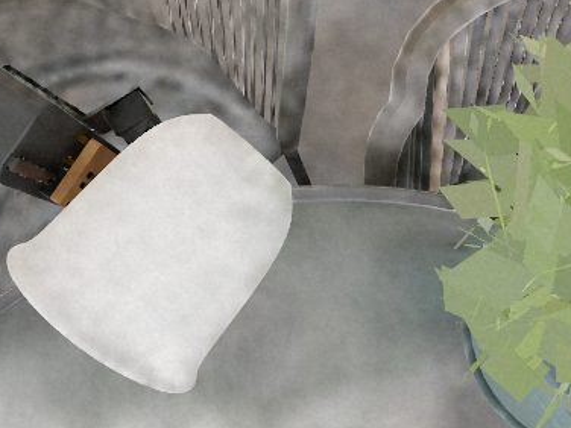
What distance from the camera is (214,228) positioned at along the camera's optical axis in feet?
0.726

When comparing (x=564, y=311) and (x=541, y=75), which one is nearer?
(x=564, y=311)

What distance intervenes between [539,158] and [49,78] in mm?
768

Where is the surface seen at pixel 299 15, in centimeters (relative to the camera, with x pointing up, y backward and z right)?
(20.8, -62.6, 1.7)

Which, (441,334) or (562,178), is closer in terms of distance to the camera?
(562,178)

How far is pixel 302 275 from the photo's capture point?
42.0cm

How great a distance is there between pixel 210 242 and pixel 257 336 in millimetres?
201

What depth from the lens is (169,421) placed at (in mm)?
392

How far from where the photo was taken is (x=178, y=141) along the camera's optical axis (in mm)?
229

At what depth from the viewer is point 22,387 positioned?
1.340 feet

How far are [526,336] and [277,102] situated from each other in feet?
3.700

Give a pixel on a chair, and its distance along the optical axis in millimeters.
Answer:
(79, 11), 877 millimeters

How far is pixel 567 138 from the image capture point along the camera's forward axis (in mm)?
208

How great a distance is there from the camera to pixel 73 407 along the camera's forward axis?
1.314 ft

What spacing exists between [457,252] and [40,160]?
281 millimetres

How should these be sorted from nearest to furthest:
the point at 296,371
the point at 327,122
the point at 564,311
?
the point at 564,311 → the point at 296,371 → the point at 327,122

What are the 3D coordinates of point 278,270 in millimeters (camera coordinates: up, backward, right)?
(-43, -423, -4)

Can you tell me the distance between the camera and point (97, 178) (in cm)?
23.9
